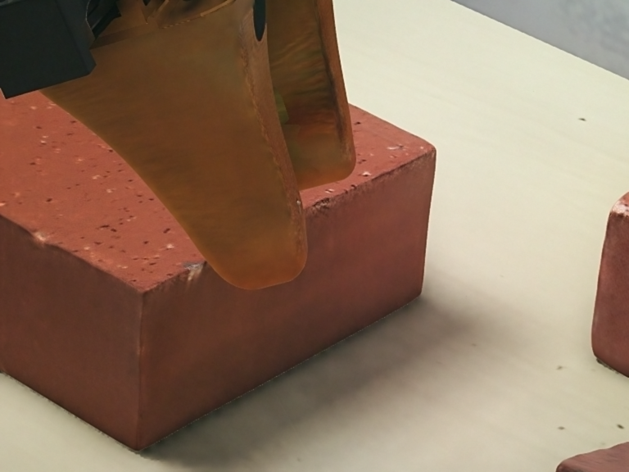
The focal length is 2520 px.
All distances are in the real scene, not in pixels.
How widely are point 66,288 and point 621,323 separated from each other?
0.16 meters

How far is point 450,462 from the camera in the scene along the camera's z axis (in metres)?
0.68

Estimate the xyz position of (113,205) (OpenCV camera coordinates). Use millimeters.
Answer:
(-55, -8, 684)

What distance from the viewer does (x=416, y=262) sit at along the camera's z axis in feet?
2.44

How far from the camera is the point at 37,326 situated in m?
0.68

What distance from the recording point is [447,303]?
0.75 meters

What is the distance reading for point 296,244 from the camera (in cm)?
57.4

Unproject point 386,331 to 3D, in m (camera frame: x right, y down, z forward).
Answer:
(0.021, 0.028, 0.734)

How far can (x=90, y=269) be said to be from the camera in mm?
659

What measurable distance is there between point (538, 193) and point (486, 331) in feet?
0.29

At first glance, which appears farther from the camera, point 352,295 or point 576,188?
point 576,188

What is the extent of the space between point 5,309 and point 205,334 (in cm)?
5.8

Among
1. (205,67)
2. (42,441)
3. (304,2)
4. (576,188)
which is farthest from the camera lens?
(576,188)

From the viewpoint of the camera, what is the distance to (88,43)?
506 millimetres

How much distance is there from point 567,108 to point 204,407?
232mm

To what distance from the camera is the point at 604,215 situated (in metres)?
0.80

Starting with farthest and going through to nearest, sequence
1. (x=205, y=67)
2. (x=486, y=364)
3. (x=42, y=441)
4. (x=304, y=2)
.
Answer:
(x=486, y=364) → (x=42, y=441) → (x=304, y=2) → (x=205, y=67)

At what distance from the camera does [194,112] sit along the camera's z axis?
1.817 ft

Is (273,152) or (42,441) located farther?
(42,441)

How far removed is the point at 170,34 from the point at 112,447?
0.17m

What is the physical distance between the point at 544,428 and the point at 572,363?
0.117 ft

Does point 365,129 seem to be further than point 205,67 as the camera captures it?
Yes

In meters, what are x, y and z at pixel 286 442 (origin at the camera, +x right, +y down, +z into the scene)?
(-0.008, 0.056, 0.681)
